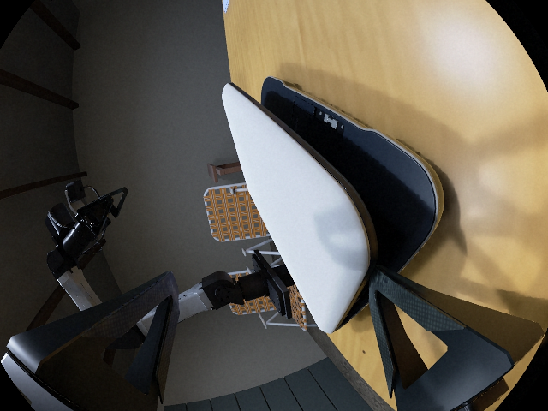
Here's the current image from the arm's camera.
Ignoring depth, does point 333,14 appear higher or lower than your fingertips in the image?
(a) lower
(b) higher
b

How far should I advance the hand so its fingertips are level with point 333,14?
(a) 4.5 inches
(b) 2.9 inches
a

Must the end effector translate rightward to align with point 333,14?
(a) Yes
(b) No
a

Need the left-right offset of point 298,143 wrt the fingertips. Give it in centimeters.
Right 1.4 centimeters.

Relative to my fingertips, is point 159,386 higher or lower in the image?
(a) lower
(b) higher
a

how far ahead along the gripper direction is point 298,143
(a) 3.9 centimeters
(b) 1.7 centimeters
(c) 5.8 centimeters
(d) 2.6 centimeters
a

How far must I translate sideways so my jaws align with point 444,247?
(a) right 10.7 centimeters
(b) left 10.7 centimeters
a

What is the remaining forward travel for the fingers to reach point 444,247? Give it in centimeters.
1.0 centimeters.

